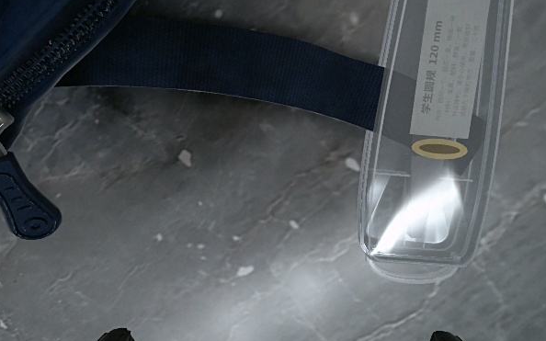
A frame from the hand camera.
Input: distance the spot at (134,50) and the spot at (137,214)
[cm] Leave out the unit.
Output: 6
Input: From the camera, how far is the spot at (312,300) in cm? Leave out the unit.
Output: 15
Input: Depth reading at the spot at (137,214) in cm? Leave out the unit.
Output: 14
Input: Taking 11 cm as the threshold, is the spot at (194,136) beyond it from the camera? (Y/N)
Output: Y
Input: What distance is there between the spot at (79,10) and the spot at (186,331) in cm? Leave out the unit.
Output: 12
Input: How far is the spot at (134,50) from me, looking through this camera in cm? Leave out the unit.
Output: 11
Input: Tell me the distance between the camera and the spot at (79,10). [cm] Leave out the unit.
Output: 8
Input: I'd like the distance from the camera to the spot at (116,39). [cm] Leave out the unit.
Output: 11
